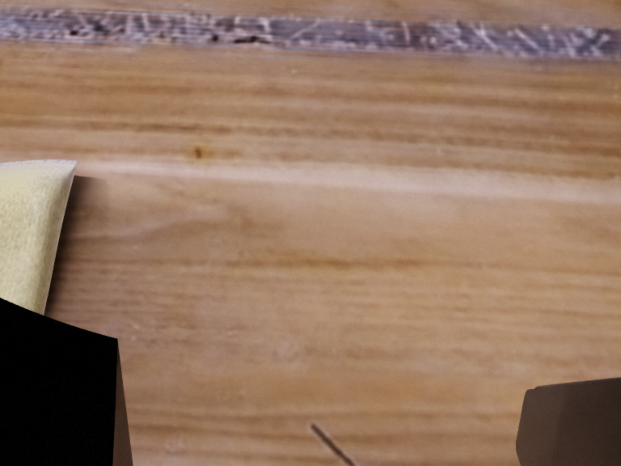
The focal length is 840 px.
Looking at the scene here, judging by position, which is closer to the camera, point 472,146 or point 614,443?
point 614,443

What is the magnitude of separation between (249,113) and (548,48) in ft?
0.475

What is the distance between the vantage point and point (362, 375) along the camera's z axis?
31.7cm

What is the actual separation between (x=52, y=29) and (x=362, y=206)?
175 millimetres

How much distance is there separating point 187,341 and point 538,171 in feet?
0.543

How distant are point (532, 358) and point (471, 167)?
0.088 metres

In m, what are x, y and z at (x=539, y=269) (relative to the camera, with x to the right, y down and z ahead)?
(0.092, 0.015, 0.341)

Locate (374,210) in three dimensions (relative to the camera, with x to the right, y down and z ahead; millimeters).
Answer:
(27, -9, 353)

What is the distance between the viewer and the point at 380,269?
0.340 meters

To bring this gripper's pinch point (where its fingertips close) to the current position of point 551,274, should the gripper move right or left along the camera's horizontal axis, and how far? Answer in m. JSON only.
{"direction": "right", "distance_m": 0.102}

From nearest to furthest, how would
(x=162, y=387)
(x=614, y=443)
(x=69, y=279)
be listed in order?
(x=614, y=443)
(x=162, y=387)
(x=69, y=279)

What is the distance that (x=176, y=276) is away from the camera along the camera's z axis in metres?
0.336

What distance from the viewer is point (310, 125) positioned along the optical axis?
37.4cm

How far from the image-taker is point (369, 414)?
31.0cm

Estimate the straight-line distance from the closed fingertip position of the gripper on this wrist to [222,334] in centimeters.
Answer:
20.3

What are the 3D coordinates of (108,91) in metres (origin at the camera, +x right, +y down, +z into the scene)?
(-0.092, -0.065, 0.381)

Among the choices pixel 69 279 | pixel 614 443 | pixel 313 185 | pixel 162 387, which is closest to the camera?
pixel 614 443

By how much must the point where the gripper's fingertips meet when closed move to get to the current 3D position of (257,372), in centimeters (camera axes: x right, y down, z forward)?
(-1.4, 2.6, 19.4)

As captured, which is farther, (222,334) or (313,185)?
(313,185)

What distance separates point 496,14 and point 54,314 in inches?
9.76

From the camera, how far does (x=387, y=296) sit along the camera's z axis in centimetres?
33.4

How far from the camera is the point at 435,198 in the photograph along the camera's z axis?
357 millimetres

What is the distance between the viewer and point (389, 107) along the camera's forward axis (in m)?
0.380

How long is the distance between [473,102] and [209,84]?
12.0 cm

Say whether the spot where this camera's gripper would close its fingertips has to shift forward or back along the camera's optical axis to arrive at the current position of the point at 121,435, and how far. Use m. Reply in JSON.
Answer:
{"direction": "back", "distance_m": 0.105}

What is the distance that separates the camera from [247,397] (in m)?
0.312
